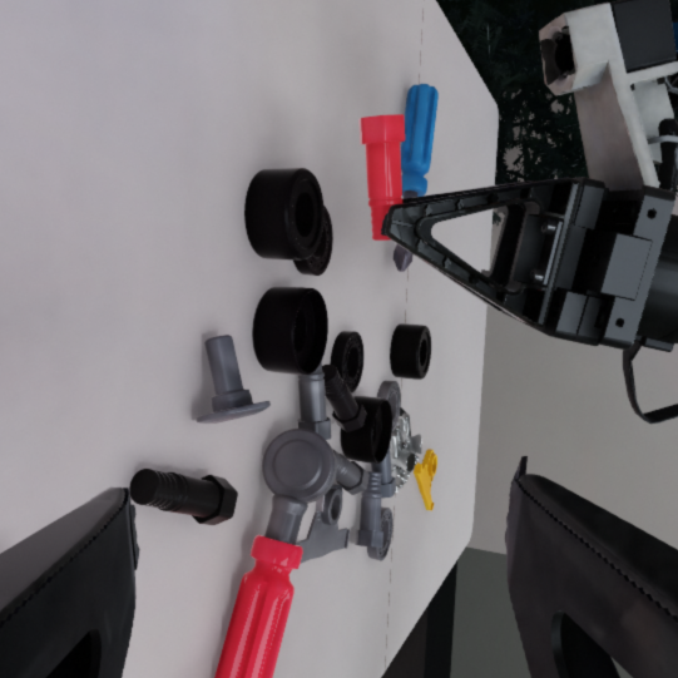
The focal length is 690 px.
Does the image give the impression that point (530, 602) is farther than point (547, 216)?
No

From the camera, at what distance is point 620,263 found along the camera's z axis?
268 mm

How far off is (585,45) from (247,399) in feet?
0.669

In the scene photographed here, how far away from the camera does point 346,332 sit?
0.452 m

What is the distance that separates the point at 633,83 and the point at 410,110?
267 millimetres

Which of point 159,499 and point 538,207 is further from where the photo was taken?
point 538,207

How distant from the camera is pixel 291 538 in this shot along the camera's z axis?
345 millimetres

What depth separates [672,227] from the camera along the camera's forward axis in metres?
0.300

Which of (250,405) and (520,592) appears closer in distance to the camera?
(520,592)

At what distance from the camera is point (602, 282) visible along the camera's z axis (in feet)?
0.883

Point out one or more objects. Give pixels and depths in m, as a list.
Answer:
- black tire (291, 211): 0.321 m
- black bolt (157, 489): 0.256 m
- red handled grey ratchet (255, 642): 0.325 m

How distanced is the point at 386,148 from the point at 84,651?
0.247m

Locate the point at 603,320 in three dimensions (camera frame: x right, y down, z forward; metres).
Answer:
(0.104, -0.007, 0.276)

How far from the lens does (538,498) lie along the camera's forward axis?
0.085 m

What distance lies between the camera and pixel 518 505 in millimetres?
91

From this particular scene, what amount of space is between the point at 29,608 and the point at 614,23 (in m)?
0.309

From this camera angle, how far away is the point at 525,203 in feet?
0.978

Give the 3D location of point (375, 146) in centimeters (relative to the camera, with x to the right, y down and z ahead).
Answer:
(1.5, -8.2, 29.3)
